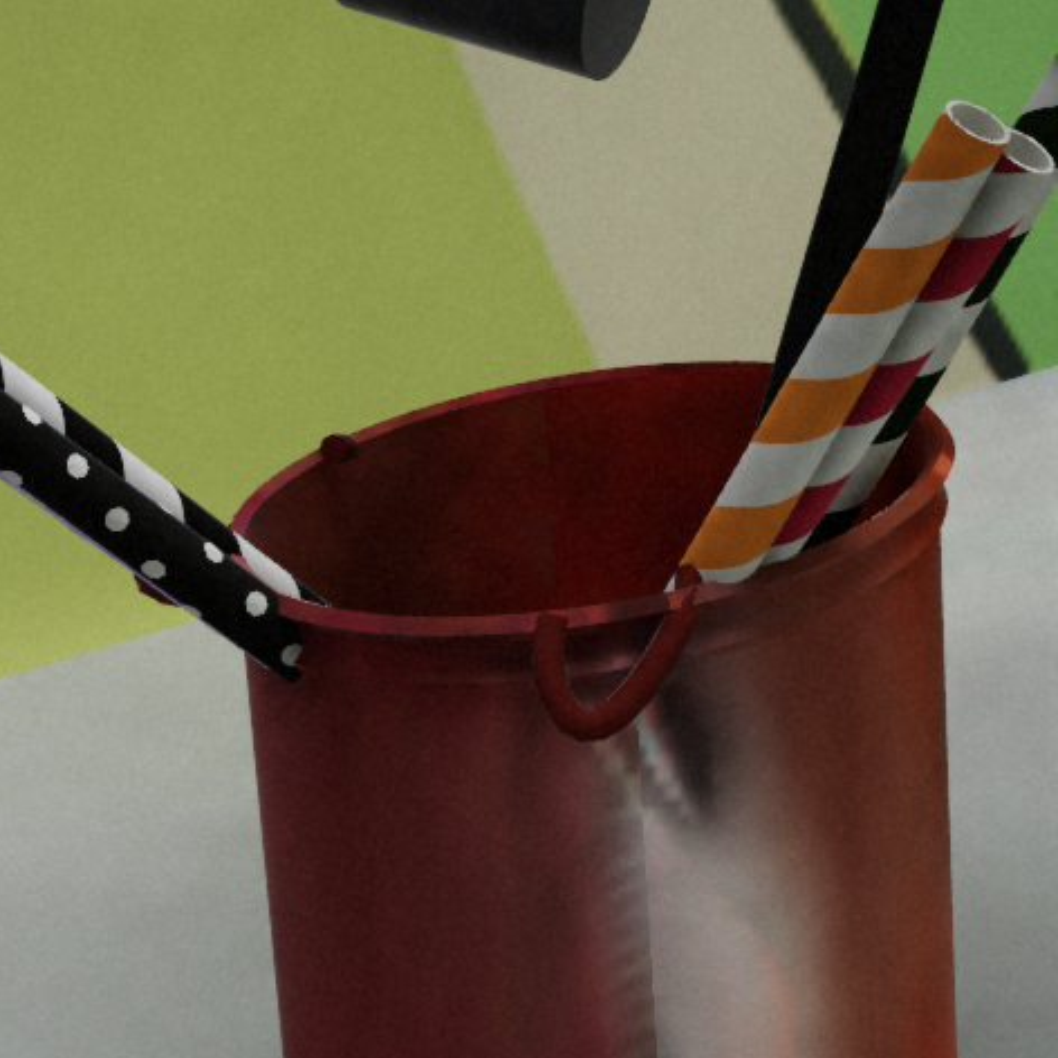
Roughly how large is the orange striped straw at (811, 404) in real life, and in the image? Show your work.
True size ≈ 7.3 cm
Edge pixels: (707, 582), (985, 110)
Size in the image = √((985 − 707)² + (582 − 110)²) = 548 px
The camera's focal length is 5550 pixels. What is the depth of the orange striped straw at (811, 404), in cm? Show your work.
Distance = focal length × true size / size in the image = 5550 × 7.3 / 548 = 73.9 cm
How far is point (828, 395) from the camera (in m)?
0.707
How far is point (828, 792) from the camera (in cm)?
74.0
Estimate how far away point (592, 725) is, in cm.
71.7
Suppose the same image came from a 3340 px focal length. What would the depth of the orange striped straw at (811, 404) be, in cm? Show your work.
Distance = focal length × true size / size in the image = 3340 × 7.3 / 548 = 44.5 cm
